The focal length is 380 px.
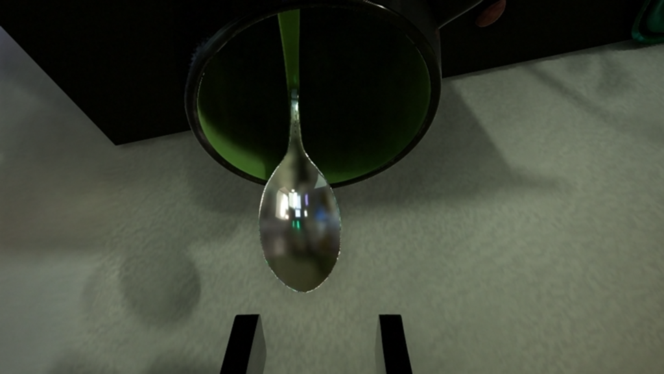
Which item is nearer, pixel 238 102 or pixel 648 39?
pixel 238 102

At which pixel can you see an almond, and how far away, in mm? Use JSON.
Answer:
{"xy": [486, 17], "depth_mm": 223}

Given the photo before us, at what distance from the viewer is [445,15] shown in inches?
4.99

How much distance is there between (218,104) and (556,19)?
216mm

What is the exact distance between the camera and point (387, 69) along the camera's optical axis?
0.629 feet

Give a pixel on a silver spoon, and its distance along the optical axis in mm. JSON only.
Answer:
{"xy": [303, 235], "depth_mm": 157}

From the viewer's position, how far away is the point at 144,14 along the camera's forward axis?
20.5cm

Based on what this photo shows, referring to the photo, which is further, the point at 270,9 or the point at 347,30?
the point at 347,30

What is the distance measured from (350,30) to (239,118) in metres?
0.084

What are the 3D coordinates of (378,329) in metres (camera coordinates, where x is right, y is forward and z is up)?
(0.014, 0.117, -0.044)

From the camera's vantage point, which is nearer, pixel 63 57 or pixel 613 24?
pixel 63 57

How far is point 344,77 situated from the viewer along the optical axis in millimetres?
211

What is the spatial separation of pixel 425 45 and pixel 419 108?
0.038 metres

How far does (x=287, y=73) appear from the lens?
156 millimetres

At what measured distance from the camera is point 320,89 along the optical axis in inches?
8.36

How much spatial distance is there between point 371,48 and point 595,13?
15.3 centimetres

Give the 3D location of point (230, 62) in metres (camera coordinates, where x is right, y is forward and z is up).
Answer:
(-0.052, 0.193, 0.064)

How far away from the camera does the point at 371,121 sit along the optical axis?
0.607 ft

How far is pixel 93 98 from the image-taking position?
24.4 centimetres
